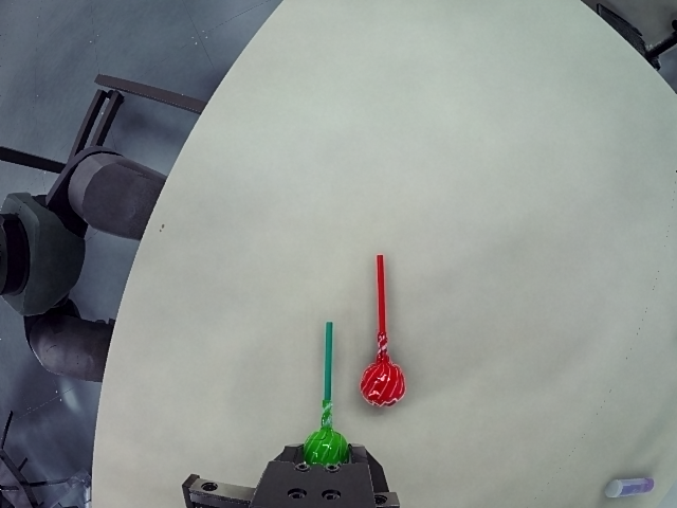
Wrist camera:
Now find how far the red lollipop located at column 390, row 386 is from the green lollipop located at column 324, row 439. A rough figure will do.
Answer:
Straight line: 5 centimetres.
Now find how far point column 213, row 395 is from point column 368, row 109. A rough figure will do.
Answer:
Straight line: 22 centimetres.
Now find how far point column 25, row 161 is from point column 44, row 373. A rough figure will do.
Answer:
Straight line: 116 centimetres.
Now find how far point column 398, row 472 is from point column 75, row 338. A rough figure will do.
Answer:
Straight line: 41 centimetres.
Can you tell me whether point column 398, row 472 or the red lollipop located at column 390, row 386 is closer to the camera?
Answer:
The red lollipop located at column 390, row 386.
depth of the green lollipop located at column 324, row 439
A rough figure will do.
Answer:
Close to 15 centimetres.
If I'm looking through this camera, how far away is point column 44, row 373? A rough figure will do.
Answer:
I'd say 101 centimetres.
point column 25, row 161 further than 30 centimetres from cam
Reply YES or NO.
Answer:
YES
